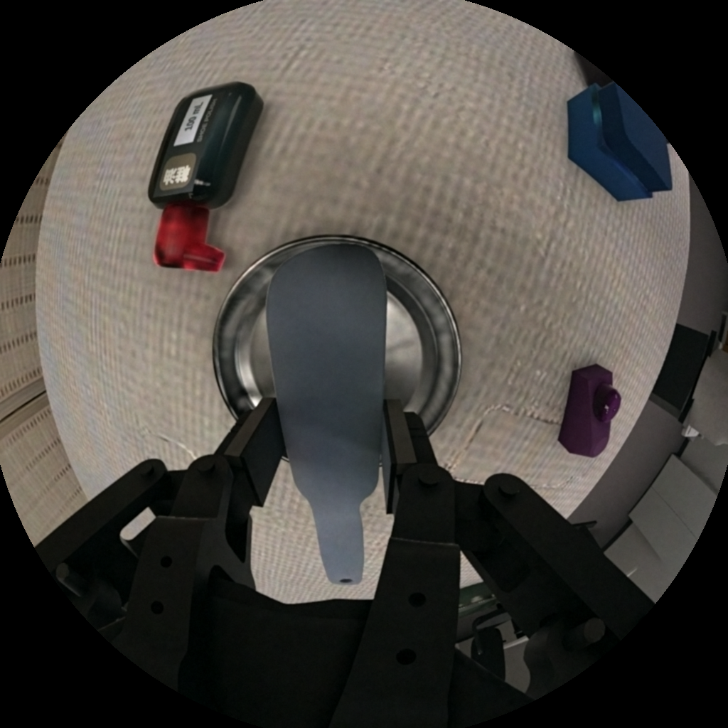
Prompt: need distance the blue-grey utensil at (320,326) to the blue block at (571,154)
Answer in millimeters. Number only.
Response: 203

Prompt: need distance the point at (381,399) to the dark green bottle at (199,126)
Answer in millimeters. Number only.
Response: 158

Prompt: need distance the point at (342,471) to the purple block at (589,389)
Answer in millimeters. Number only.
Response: 172

